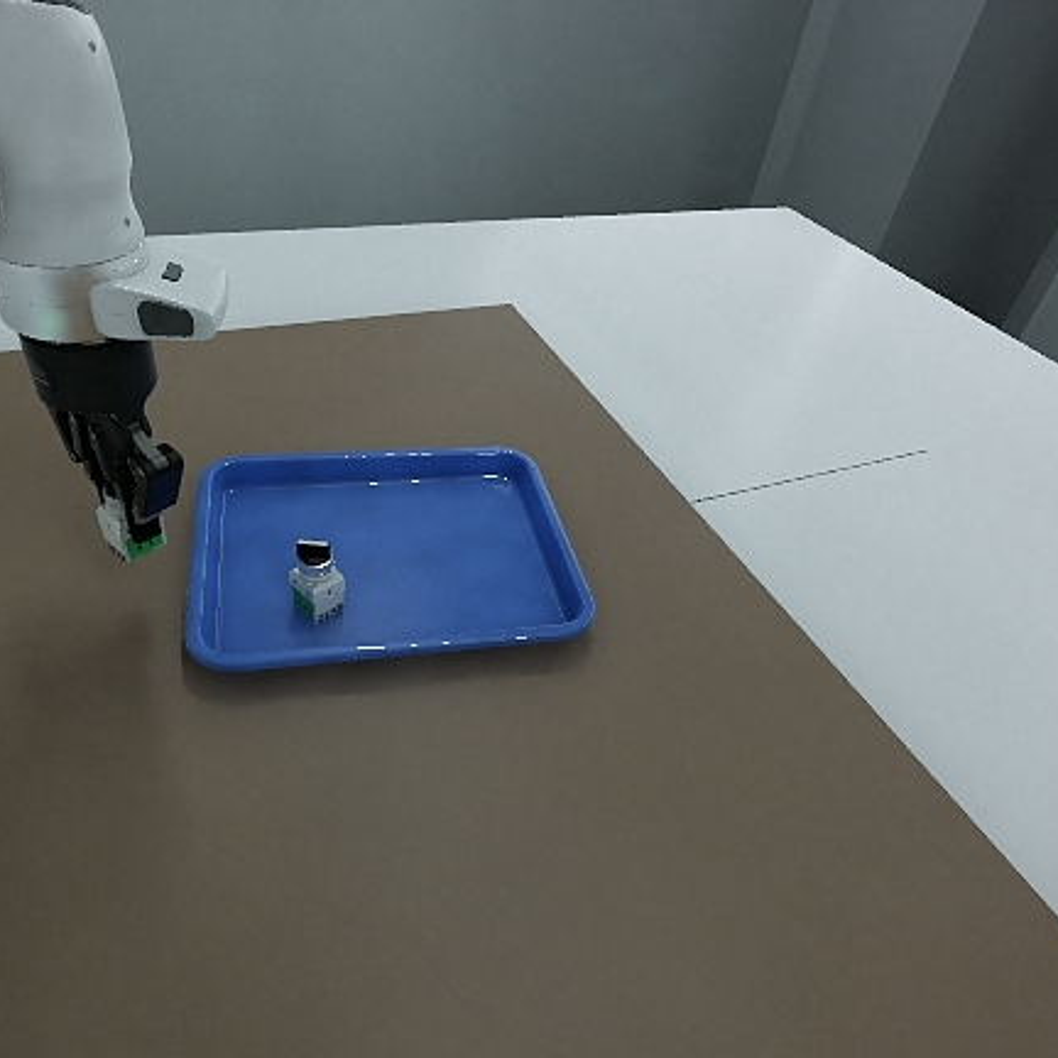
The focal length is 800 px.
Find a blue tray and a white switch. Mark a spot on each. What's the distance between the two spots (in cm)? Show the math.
Blue tray: at (464, 542), depth: about 76.3 cm
White switch: at (108, 513), depth: about 59.1 cm
Gap in the image plane: about 25.6 cm
Depth gap = 76.3 - 59.1 = 17.2 cm
Straight-line distance = sqrt(gap in the image plane^2 + depth gap^2) = sqrt(25.6^2 + 17.2^2) = 30.8 cm
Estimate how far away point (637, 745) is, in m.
0.61
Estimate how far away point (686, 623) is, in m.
0.72
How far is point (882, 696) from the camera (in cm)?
68.3
